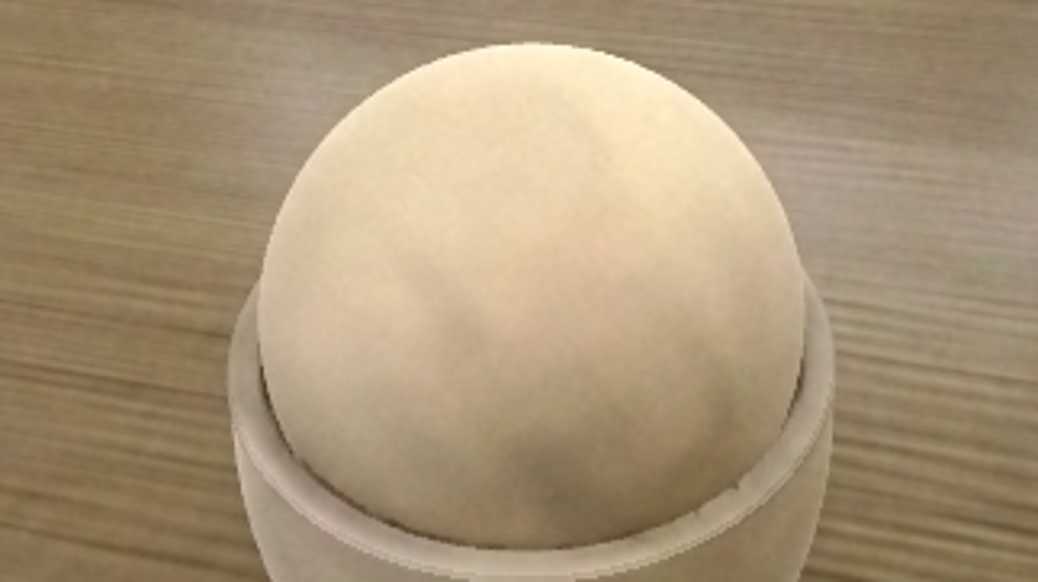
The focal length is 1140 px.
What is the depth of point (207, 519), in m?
0.15
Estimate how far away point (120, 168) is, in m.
0.20
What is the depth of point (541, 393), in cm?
6.9
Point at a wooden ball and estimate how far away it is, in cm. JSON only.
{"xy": [596, 236], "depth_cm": 7.0}
